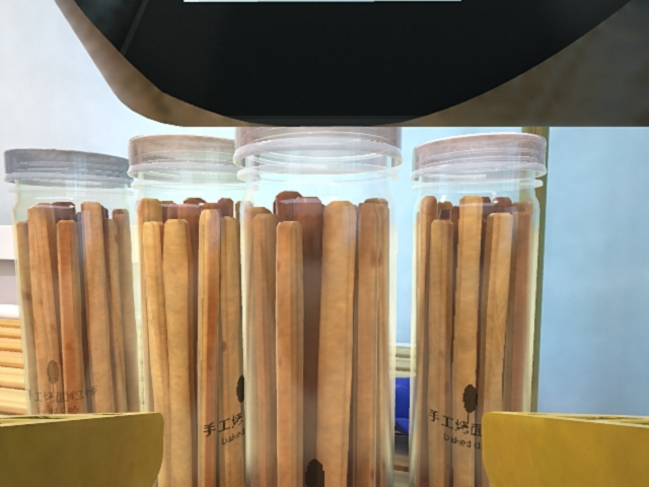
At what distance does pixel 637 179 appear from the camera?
16.42 inches

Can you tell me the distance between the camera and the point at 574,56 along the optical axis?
0.014 meters

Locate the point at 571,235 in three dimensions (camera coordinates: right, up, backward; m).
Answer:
(0.319, 0.010, -0.436)

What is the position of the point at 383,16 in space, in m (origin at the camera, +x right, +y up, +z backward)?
(0.004, 0.014, -0.021)

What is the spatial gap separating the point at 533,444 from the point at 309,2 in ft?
0.268

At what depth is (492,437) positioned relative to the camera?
8.1cm

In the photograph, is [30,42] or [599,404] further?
[30,42]

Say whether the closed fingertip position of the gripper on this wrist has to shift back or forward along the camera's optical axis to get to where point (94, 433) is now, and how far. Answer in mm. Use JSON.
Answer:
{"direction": "back", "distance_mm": 24}

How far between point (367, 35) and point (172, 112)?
13mm

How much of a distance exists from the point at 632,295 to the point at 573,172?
17.3cm

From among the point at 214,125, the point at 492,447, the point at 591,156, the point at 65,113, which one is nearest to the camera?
the point at 214,125

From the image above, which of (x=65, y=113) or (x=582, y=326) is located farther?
(x=65, y=113)

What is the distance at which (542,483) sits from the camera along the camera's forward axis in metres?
0.063

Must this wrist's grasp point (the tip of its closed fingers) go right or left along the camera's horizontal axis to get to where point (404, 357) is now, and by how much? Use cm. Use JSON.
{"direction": "right", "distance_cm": 10.1}

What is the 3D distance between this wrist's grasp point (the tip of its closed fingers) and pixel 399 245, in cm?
41.0

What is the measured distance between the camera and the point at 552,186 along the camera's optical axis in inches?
17.15

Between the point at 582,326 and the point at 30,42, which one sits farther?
the point at 30,42

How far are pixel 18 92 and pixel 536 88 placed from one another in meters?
0.819

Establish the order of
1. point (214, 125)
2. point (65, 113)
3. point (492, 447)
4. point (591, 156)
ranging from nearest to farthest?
1. point (214, 125)
2. point (492, 447)
3. point (591, 156)
4. point (65, 113)

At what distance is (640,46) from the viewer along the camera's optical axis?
1.3 centimetres

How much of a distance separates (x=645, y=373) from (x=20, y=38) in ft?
3.503

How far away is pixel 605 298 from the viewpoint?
434 mm

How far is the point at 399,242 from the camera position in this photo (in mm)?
479

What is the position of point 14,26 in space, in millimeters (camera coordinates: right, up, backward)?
(-525, 367, -572)

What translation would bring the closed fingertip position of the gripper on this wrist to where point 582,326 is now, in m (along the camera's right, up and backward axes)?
(0.339, -0.059, -0.356)

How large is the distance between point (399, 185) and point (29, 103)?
0.638 metres

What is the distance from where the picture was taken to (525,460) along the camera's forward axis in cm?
6.9
